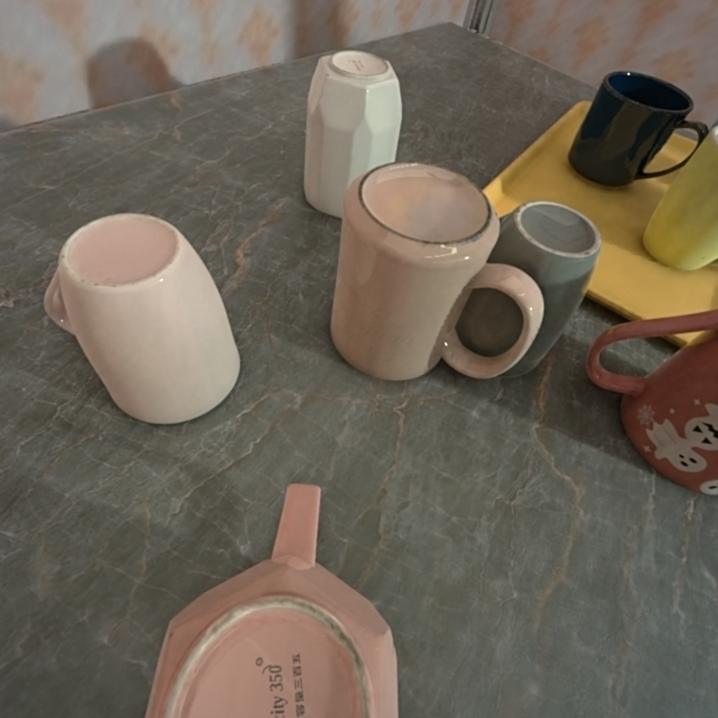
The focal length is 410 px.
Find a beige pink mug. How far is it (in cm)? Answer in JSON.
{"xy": [411, 263], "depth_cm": 20.3}
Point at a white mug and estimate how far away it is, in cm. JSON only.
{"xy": [339, 83], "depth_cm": 30.7}
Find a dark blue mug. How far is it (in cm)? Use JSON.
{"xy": [620, 112], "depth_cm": 40.9}
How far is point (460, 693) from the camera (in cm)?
19.5
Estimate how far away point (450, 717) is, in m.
0.190
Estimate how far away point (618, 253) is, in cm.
40.2
